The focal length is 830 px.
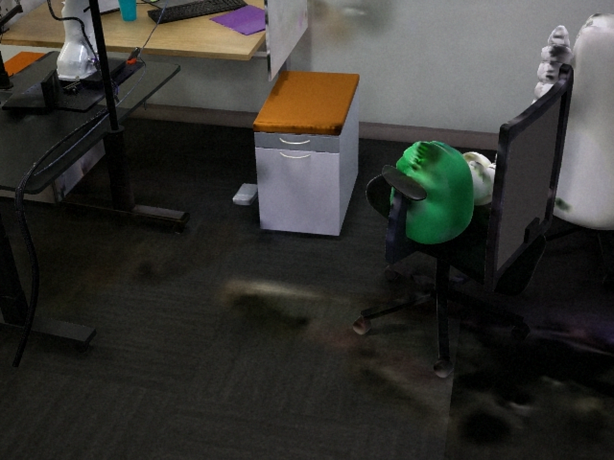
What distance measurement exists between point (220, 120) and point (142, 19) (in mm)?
860

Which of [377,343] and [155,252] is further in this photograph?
[155,252]

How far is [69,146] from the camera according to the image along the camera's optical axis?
8.902 feet

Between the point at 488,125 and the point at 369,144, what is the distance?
60.8cm

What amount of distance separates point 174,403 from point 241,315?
1.628 ft

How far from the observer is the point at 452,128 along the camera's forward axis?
13.752 ft

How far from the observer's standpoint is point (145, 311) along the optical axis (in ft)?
10.398

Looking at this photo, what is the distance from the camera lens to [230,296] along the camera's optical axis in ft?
10.617

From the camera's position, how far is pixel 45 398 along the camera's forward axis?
2.794 m

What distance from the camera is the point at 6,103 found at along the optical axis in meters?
2.937

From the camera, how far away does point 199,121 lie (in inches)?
177.80

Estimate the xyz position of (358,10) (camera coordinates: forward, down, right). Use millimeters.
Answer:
(3973, -1059, 247)

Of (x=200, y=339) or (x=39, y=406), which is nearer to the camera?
(x=39, y=406)

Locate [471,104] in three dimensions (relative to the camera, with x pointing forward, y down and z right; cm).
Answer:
(409.7, -62.1, 81.6)

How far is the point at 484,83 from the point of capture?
4.022 metres

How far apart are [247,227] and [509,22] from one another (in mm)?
1548

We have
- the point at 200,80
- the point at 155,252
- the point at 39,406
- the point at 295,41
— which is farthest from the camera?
the point at 200,80
